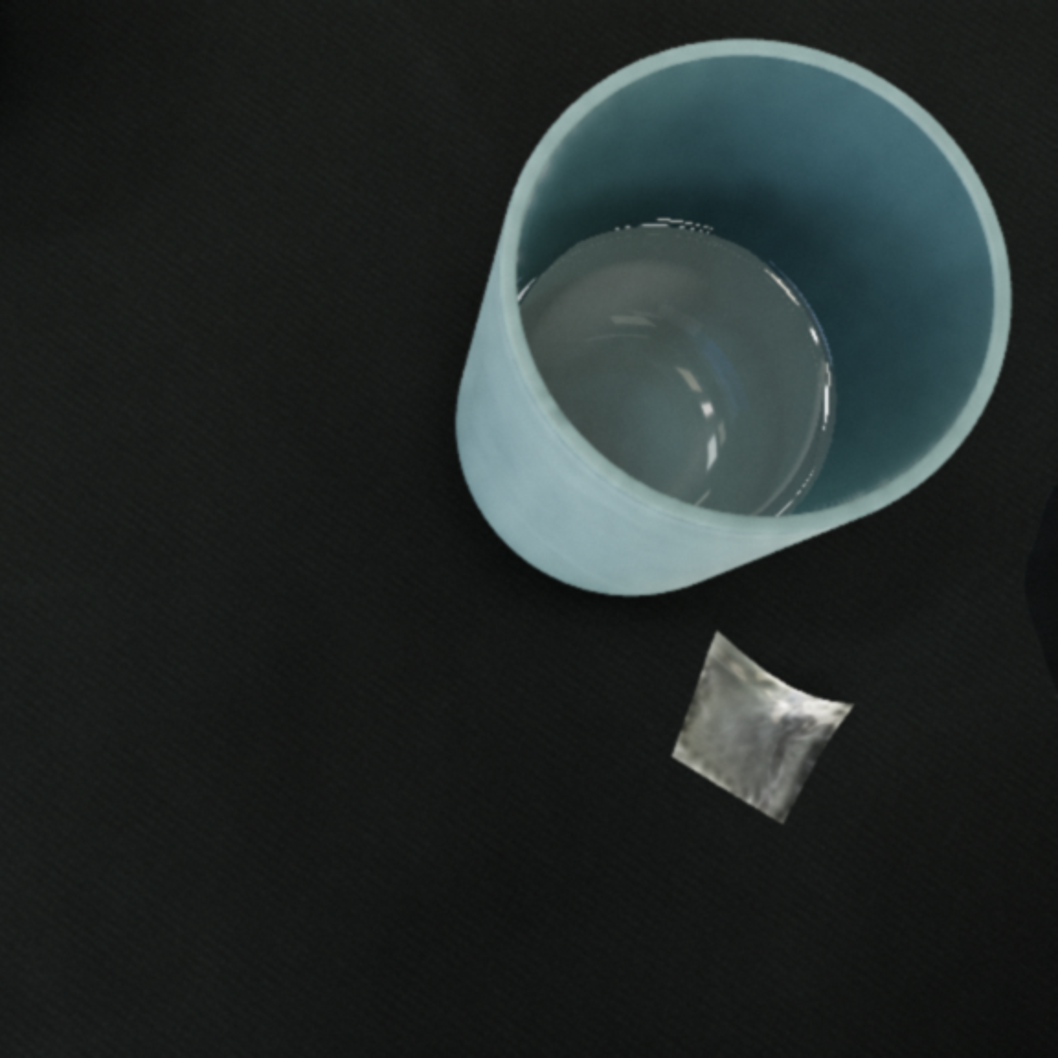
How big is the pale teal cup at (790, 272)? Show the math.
Physical size ≈ 8.7 cm
Edges: (457, 406), (986, 194)
Size in pixels = √((986 - 457)² + (406 - 194)²) = 570 px
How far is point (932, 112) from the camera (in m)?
0.32
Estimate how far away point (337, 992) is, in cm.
29.2
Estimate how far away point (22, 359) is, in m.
0.31
